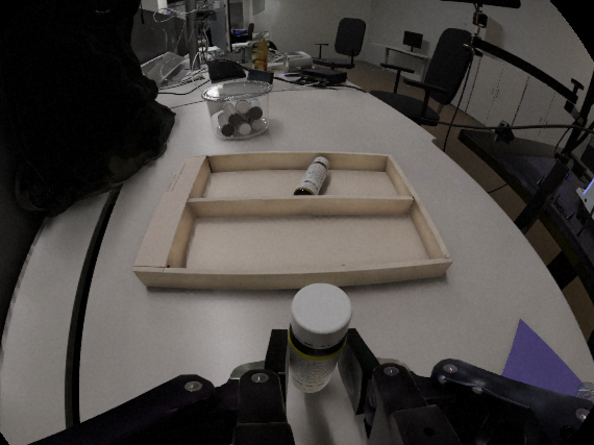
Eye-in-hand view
**Question:** Let me know the depth of the clear round tub at (227, 116). Round it.
**Answer:** 0.35 m

**Question:** Let me know the depth of the wooden tray at (361, 232). Round it.
**Answer:** 0.24 m

**Question:** Let me know the depth of the spot at (302, 316). Round it.
**Answer:** 0.07 m

**Question:** Let me know the depth of the spot at (39, 245). Round it.
**Answer:** 0.21 m

**Question:** Let me know the depth of the spot at (474, 346). Round it.
**Answer:** 0.15 m

**Question:** Let me know the depth of the spot at (120, 32). Round it.
**Answer:** 0.27 m

